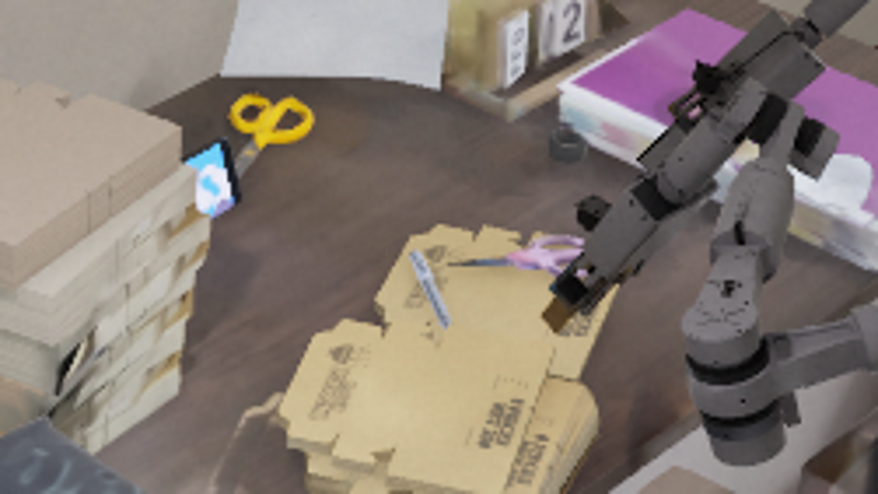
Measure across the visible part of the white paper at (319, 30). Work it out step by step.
Actual size ≈ 24.3 cm
Edges: (234, 25), (444, 39)
Size in pixels = √((444 − 234)² + (39 − 25)²) = 210 px
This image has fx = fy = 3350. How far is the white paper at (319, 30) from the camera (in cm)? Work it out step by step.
Distance = focal length × actual size ÷ size in pixels = 3350 × 24.3 ÷ 210 = 387.6 cm
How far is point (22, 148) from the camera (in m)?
3.053
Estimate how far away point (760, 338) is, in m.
2.633
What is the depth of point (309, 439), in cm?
303.0
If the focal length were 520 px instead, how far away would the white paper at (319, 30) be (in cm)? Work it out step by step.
Distance = focal length × actual size ÷ size in pixels = 520 × 24.3 ÷ 210 = 60.2 cm
